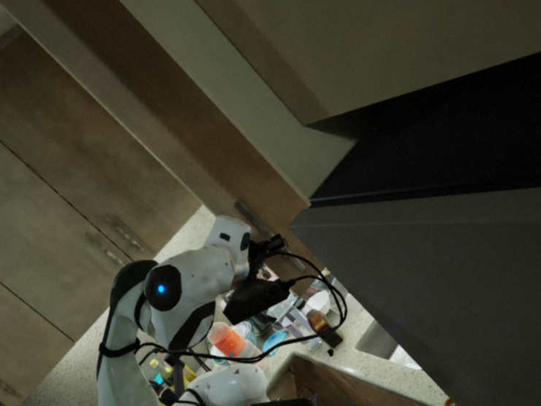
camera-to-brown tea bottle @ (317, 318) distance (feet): 6.8
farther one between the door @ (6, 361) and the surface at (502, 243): door @ (6, 361)
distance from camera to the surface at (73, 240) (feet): 7.5
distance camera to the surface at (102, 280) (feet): 7.6
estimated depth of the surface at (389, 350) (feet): 6.9
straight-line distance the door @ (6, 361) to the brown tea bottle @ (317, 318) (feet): 3.6
